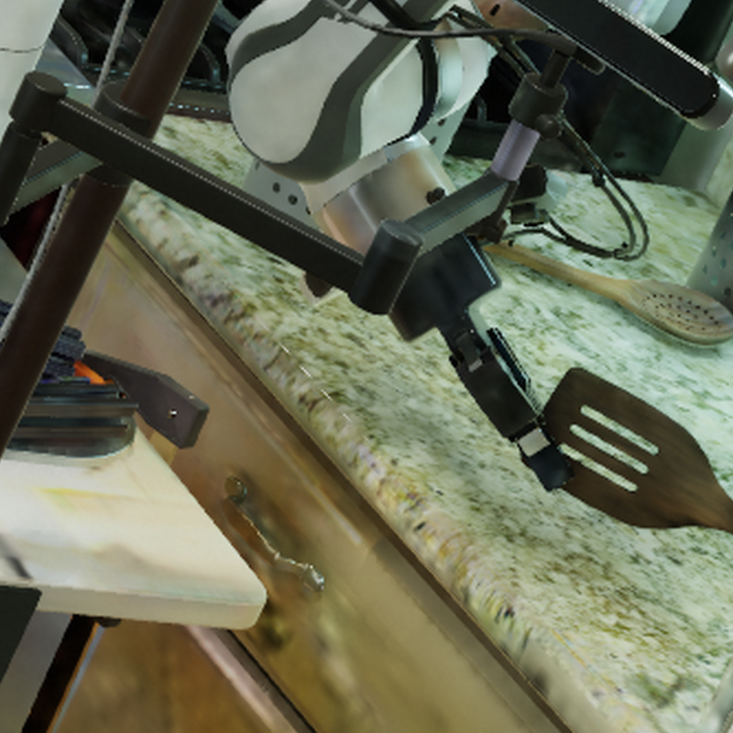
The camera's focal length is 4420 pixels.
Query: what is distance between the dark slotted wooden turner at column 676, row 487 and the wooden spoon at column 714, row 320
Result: 0.42 m.
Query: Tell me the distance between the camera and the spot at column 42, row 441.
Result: 2.64 m.
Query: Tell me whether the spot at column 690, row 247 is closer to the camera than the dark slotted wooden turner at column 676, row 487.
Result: Nope.
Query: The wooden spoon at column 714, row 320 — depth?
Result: 3.20 m.
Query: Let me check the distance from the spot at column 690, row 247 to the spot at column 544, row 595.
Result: 0.70 m.
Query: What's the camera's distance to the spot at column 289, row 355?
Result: 2.87 m.
